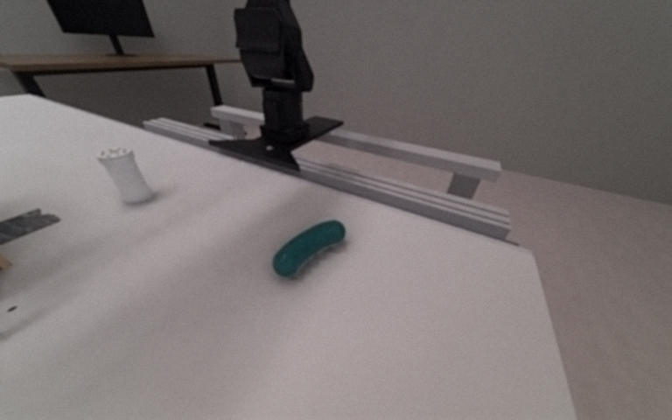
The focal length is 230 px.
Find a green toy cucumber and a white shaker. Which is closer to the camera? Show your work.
Green toy cucumber: pixel (315, 238), depth ≈ 19.2 cm
White shaker: pixel (125, 185), depth ≈ 24.1 cm
Depths: 19.2 < 24.1
Closer to the camera: green toy cucumber
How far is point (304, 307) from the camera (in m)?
0.164
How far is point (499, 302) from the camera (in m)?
0.176
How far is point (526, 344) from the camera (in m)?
0.151
